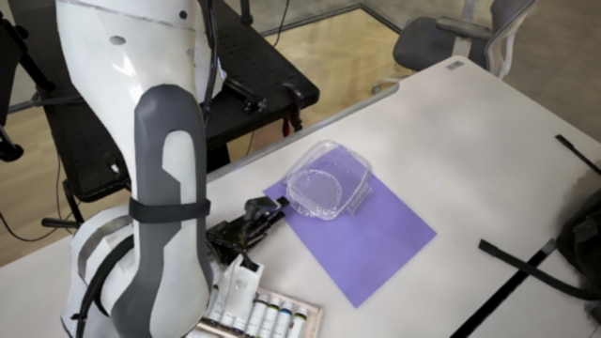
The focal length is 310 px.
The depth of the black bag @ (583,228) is 63 centimetres.
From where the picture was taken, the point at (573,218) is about 71 centimetres away.
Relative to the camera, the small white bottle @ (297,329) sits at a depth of 56 centimetres.
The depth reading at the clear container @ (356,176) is 71 centimetres.
